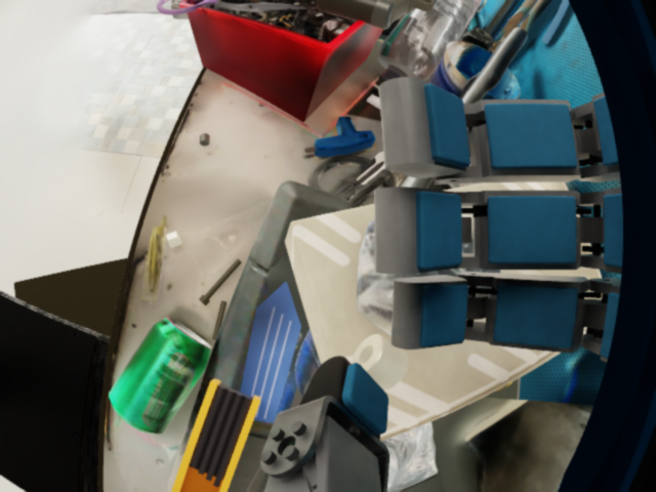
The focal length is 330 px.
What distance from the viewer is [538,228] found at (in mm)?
90

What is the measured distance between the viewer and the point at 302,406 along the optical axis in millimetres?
86

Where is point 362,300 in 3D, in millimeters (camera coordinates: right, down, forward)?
(18, 28, 166)

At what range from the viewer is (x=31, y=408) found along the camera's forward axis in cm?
50.8

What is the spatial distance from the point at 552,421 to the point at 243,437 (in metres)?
0.258

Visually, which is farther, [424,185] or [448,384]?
[424,185]

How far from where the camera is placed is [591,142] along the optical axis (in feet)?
0.278

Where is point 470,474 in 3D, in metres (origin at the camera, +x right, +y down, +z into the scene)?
(0.137, 0.219, 0.241)

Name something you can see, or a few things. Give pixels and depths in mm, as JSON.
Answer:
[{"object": "dark grey bolt", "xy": [214, 288], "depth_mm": 311}, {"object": "purple handled scissors", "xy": [216, 4], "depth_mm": 298}, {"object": "green drink can", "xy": [165, 362], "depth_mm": 231}, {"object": "red parts tray", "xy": [276, 51], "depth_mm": 307}]

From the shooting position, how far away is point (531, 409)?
238 millimetres

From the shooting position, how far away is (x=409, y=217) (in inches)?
3.48

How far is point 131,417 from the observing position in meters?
0.209

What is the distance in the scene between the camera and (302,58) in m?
0.299

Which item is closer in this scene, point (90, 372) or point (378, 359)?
point (378, 359)

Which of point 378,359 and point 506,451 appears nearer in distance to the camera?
point 378,359

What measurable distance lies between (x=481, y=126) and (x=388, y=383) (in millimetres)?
96

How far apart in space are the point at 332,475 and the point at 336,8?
36.7 centimetres

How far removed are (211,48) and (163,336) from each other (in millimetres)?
350
